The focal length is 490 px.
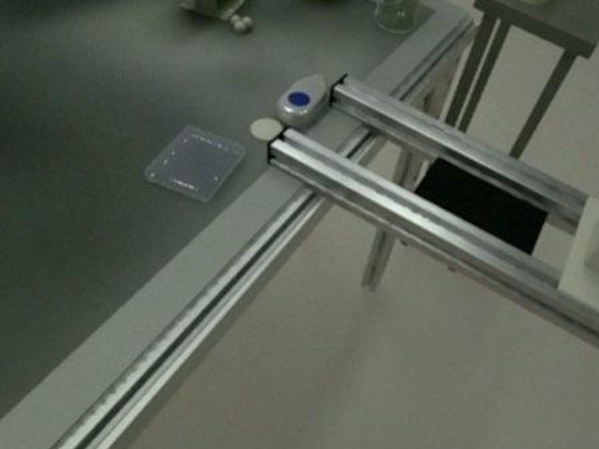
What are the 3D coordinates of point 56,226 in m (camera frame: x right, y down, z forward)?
(-0.173, 0.000, 0.412)

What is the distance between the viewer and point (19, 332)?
36.3 centimetres

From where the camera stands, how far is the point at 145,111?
491 millimetres

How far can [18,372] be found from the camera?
1.139 feet

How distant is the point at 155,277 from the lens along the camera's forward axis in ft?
1.27

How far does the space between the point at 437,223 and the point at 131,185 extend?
25.7 centimetres

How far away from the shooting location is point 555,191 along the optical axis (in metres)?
0.43

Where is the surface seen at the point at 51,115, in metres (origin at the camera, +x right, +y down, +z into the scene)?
(-0.208, -0.098, 0.482)

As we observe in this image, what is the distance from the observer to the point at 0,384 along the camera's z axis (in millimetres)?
343

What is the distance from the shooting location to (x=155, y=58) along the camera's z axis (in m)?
0.54

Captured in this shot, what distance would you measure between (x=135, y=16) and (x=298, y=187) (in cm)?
29.7

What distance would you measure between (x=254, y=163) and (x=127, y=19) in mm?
251

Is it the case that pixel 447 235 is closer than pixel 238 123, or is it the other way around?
pixel 447 235

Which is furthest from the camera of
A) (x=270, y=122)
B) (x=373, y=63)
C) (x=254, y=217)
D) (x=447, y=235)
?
(x=373, y=63)

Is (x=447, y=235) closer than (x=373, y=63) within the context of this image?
Yes

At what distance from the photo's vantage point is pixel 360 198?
413 mm

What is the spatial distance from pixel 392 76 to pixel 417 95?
0.120 feet

